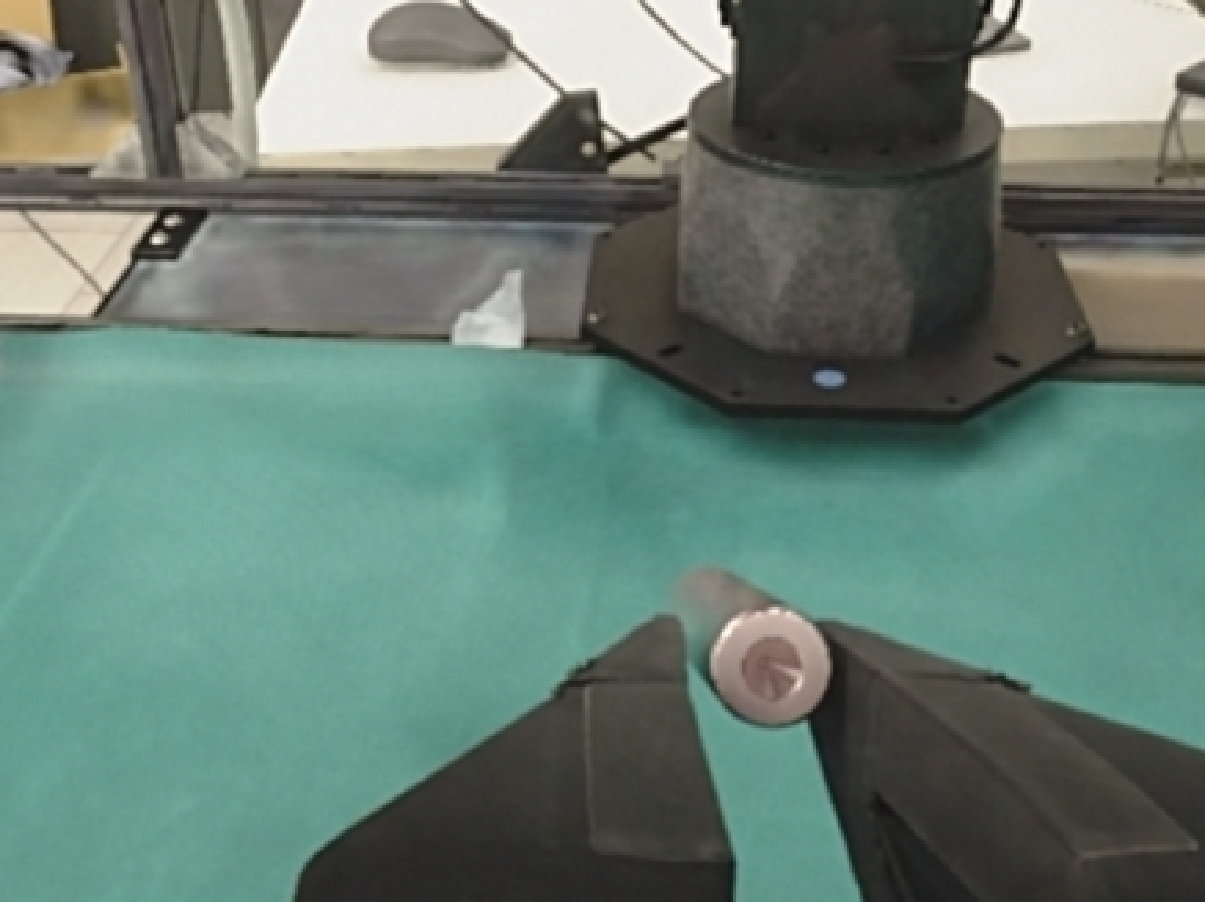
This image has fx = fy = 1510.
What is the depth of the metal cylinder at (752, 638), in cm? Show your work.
Actual size: about 1.1 cm
Edges: (706, 685), (787, 604)
Size in the image = sqrt((787 - 706)^2 + (685 - 604)^2) = 115 px
Distance from the camera = focal length * actual size / size in the image = 1510 * 1.1 / 115 = 14.4 cm
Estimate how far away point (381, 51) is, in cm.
100.4
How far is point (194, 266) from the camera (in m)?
0.732
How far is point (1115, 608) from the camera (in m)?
0.502
